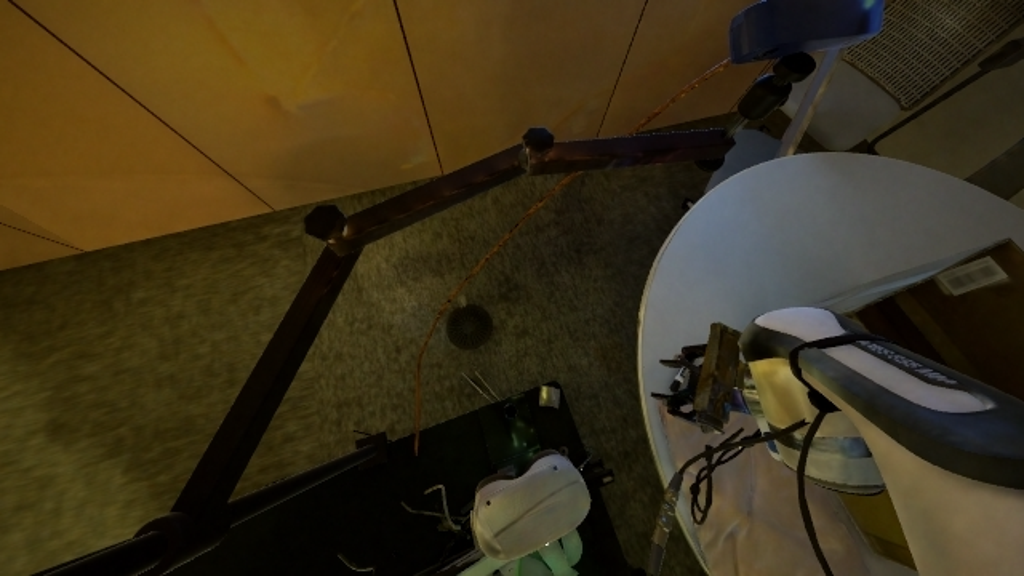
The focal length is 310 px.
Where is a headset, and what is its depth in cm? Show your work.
Pixel: (533, 509)
Edge pixels: (475, 498), (585, 518)
Apparent size = √((585 - 475)² + (518 - 498)²) = 112 px
Physical size ≈ 15.5 cm
Distance from the camera = focal length × physical size / apparent size = 310 × 15.5 / 112 = 42.9 cm
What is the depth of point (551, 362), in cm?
141.4
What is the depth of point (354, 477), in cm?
61.6
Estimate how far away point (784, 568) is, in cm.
59.6
